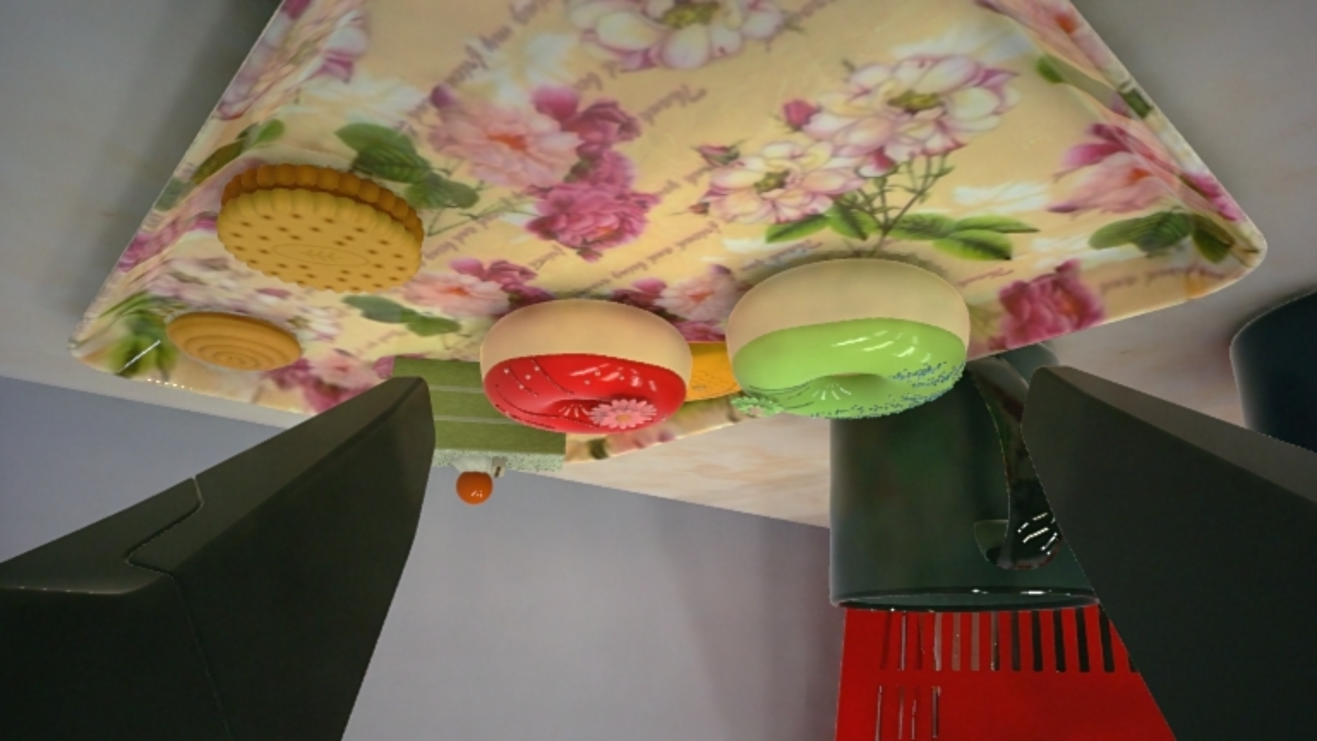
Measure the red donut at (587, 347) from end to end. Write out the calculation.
Actual size ≈ 6.7 cm
Endpoints: (480, 366), (692, 366)
Apparent size = 692 - 480 = 212 px
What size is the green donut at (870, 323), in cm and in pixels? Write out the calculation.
Actual size ≈ 6.7 cm
Endpoints: (725, 338), (968, 338)
Apparent size = 968 - 725 = 243 px
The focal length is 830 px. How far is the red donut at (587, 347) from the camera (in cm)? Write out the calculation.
Depth = focal length · actual size / apparent size = 830 · 6.7 / 212 = 26.2 cm
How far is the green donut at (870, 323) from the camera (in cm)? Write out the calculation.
Depth = focal length · actual size / apparent size = 830 · 6.7 / 243 = 22.9 cm
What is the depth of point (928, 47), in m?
0.151
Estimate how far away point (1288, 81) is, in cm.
16.4
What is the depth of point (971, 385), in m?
0.273
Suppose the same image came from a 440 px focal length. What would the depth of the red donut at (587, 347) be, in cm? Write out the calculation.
Depth = focal length · actual size / apparent size = 440 · 6.7 / 212 = 13.9 cm
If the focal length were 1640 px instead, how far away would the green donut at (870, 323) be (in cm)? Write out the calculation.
Depth = focal length · actual size / apparent size = 1640 · 6.7 / 243 = 45.2 cm
